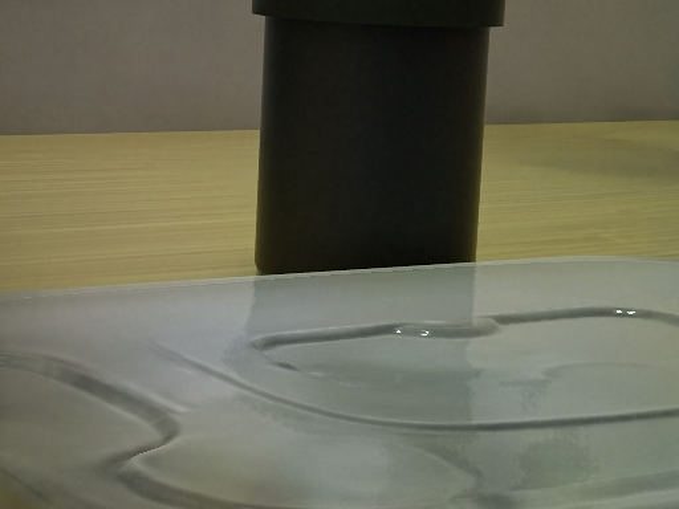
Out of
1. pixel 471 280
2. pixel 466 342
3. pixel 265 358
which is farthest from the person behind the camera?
pixel 471 280

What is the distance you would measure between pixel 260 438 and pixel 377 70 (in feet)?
0.59

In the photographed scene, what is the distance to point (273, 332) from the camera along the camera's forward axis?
332mm

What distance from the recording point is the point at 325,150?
0.43 meters

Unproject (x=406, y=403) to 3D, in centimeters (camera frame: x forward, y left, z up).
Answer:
(28.4, -1.0, -2.3)

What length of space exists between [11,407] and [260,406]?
0.124 feet

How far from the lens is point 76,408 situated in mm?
280

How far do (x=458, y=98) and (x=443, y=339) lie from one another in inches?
4.39

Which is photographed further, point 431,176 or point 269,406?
point 431,176

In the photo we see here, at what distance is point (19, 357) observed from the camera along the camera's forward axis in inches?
12.02

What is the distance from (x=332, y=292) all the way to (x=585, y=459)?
0.12 m

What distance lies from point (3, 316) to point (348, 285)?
79 mm

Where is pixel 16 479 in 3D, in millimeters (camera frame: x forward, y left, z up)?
(245, 43, -30)

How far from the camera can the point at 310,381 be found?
0.969 ft

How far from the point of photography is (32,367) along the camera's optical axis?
11.91 inches

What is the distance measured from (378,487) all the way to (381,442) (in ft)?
0.07

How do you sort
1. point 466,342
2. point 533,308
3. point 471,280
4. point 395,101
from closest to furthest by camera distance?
point 466,342 → point 533,308 → point 471,280 → point 395,101

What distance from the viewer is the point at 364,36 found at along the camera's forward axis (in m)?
0.43

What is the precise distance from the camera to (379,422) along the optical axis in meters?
0.27

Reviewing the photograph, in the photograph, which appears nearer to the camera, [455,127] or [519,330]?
[519,330]

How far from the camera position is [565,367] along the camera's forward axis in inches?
12.40

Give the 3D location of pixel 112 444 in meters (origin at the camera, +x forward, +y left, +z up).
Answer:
(0.261, 0.032, -0.027)

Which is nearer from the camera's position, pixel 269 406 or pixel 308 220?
pixel 269 406
